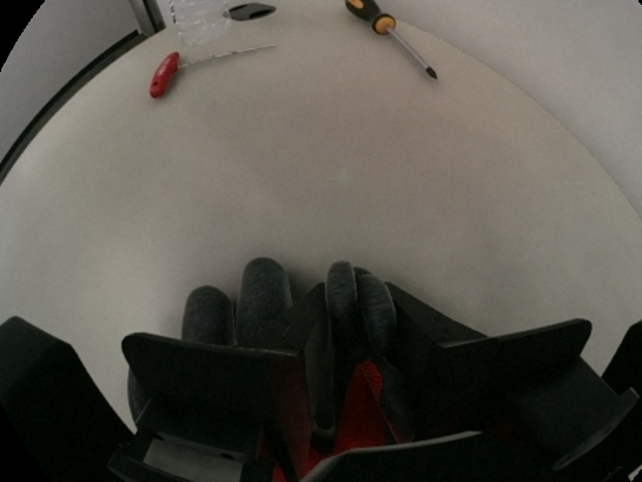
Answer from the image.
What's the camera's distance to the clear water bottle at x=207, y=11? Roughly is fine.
19cm
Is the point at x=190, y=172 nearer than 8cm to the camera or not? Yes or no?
No
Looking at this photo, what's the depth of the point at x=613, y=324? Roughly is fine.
10cm
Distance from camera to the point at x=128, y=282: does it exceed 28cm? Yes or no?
No
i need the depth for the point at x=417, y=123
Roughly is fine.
16cm
